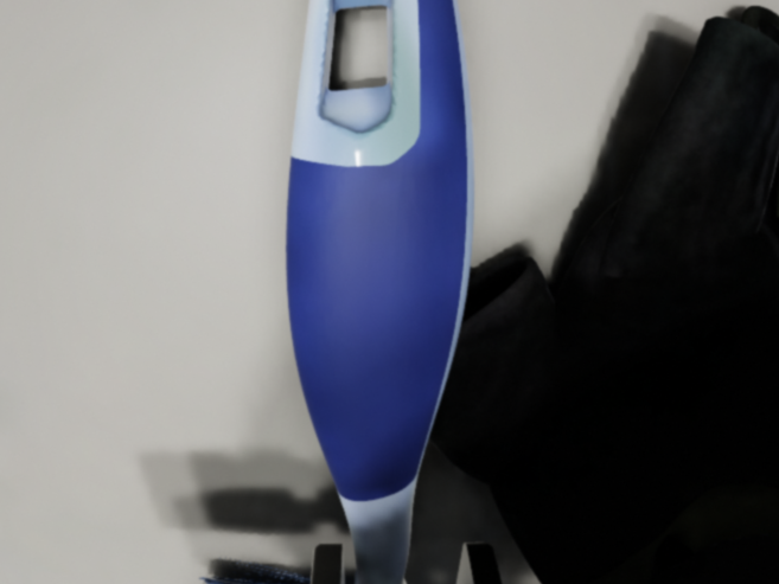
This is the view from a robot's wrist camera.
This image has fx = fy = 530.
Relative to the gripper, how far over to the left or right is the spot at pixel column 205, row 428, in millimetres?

47 mm left.

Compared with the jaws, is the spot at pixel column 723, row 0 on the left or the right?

Right.

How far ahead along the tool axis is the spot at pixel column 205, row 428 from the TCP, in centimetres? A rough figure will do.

2 cm.

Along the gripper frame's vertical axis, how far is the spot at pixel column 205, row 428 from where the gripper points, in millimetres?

27 mm up.

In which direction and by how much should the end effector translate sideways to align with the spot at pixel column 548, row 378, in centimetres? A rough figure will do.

3 cm right.

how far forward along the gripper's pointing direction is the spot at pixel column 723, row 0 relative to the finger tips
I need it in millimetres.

21 mm.

